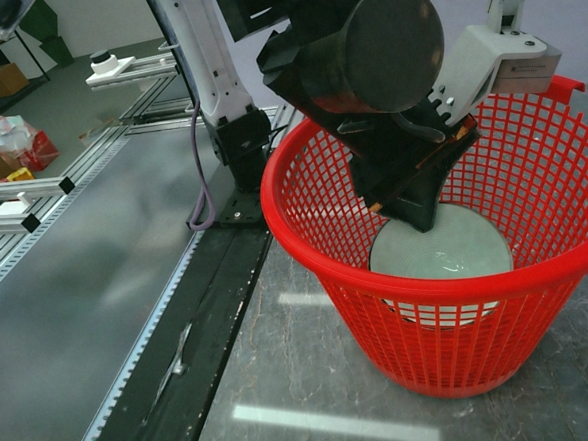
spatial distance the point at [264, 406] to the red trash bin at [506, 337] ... 253 mm
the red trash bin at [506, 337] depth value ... 256 mm
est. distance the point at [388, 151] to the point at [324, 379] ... 252 mm
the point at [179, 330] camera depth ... 500 mm
